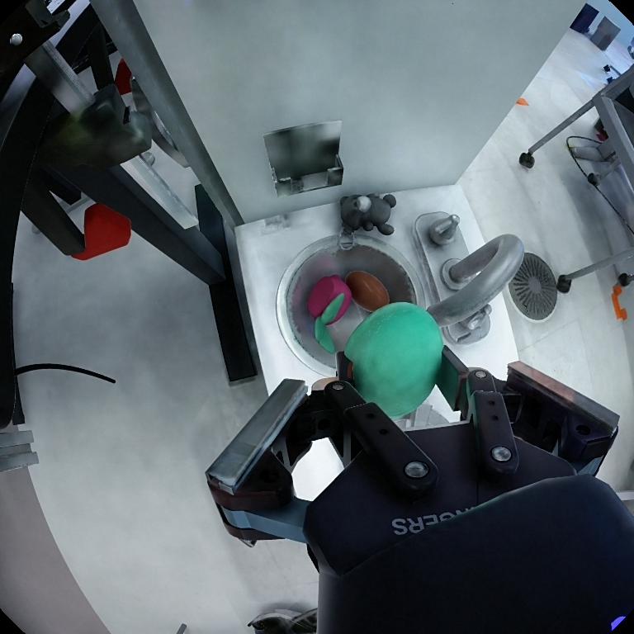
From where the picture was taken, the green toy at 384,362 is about 5.3 inches away.
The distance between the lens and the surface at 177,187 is 32.6 inches.
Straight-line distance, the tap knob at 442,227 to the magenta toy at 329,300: 5.6 inches.
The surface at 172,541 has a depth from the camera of 26.2 inches.
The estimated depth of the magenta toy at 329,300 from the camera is 12.6 inches.
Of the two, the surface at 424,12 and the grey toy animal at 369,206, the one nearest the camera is the surface at 424,12.
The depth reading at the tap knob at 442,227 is 10.6 inches.
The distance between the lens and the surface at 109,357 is 29.5 inches.
